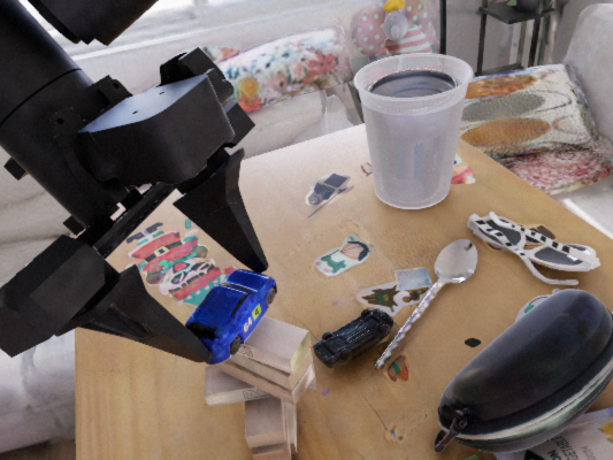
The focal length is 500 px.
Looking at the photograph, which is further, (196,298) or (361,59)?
(361,59)

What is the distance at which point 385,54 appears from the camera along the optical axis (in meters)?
1.897

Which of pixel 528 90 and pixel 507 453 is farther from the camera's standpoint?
pixel 528 90

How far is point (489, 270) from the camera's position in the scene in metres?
0.471

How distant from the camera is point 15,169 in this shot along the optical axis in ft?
0.854

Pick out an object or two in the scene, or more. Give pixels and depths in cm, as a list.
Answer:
- translucent plastic cup (406, 150): 50.5 cm
- flowered pillow (261, 85): 159.9 cm
- black glasses case (520, 384): 30.3 cm
- spoon (458, 257): 47.9 cm

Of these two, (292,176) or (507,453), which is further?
(292,176)

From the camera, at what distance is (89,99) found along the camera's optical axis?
24.7 centimetres

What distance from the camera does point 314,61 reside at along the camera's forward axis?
1.600m

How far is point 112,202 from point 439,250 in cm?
35.0

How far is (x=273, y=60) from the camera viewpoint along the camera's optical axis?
63.41 inches

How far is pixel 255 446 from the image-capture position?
331mm

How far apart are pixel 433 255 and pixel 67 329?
35.3 centimetres

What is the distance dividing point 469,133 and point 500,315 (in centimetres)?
113.3

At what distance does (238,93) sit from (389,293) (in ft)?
4.188

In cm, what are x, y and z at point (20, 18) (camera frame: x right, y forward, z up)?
(-13.6, 23.5, 10.0)

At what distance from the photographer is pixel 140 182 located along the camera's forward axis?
0.747 ft

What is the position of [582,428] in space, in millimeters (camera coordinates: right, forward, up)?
(179, 327, -129)
